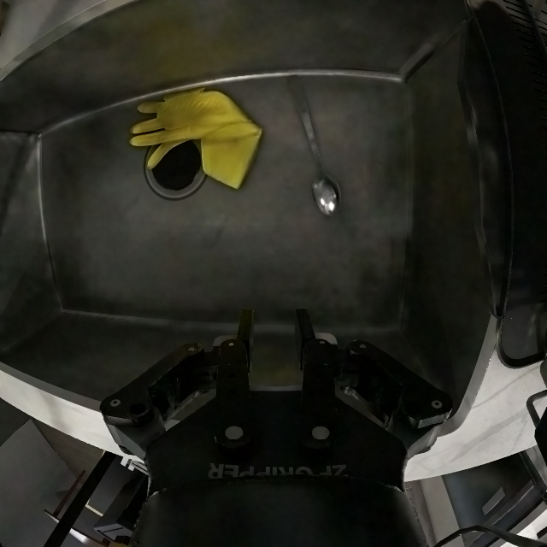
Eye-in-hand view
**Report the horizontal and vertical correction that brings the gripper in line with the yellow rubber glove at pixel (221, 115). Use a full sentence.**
The in-plane displacement between the gripper axis and the yellow rubber glove at pixel (221, 115) amounts to 0.074 m left and 0.187 m up.

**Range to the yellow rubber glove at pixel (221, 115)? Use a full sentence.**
The camera is separated from the yellow rubber glove at pixel (221, 115) by 0.345 m.

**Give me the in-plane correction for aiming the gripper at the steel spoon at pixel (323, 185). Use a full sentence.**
Relative to where the gripper currently aims, the steel spoon at pixel (323, 185) lies 0.069 m right and 0.084 m up.

